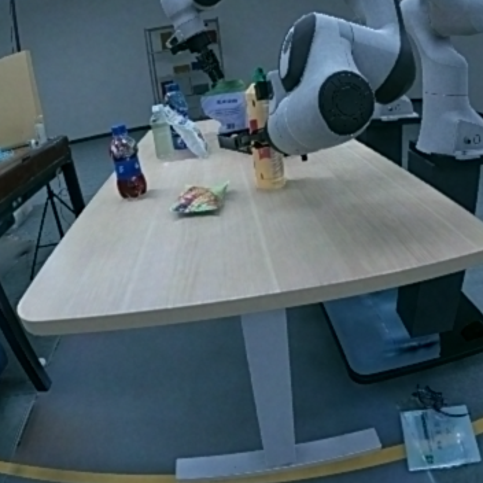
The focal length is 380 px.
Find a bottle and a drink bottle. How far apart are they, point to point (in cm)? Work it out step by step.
Bottle: at (159, 142), depth ≈ 102.1 cm
Drink bottle: at (121, 143), depth ≈ 71.3 cm
Gap in the image plane ≈ 7.4 cm
Depth gap = 102.1 − 71.3 = 30.8 cm
Total distance = √(gap in the image plane² + depth gap²) = √(7.4² + 30.8²) = 31.7 cm
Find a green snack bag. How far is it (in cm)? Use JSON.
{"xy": [210, 196], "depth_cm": 67.0}
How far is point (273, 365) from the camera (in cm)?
70.8
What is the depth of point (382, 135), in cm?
125.0
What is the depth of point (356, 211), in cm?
59.4
